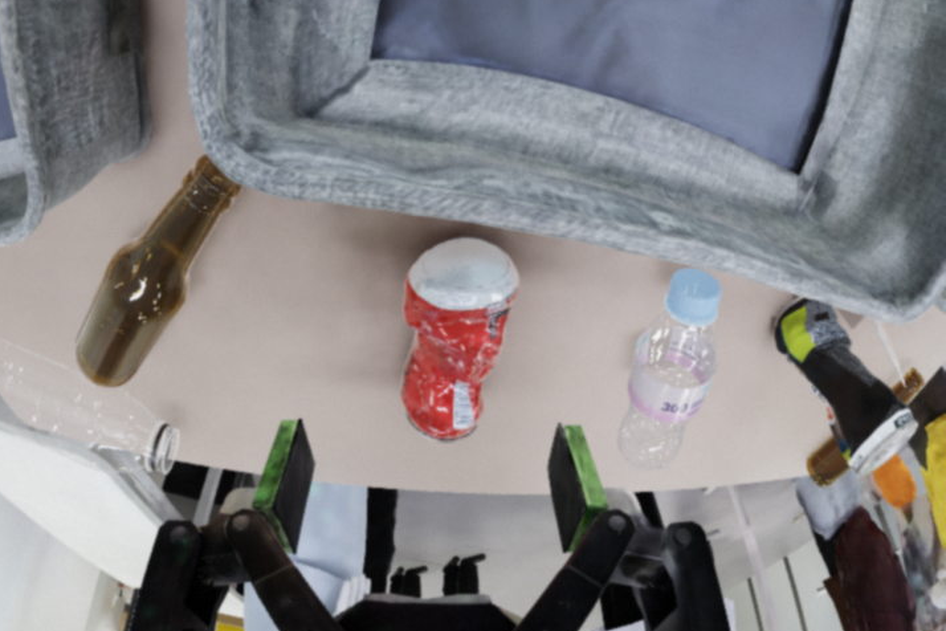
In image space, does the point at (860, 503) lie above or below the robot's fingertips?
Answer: Below.
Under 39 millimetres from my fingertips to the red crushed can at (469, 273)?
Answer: No.
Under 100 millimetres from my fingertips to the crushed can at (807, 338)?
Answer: No.
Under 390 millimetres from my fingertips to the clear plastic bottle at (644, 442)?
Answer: Yes.
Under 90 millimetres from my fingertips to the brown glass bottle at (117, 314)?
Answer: No.
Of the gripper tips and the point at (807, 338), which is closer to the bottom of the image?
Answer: The gripper tips.
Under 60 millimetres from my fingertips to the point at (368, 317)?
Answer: No.
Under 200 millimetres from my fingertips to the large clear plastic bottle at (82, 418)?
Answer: No.
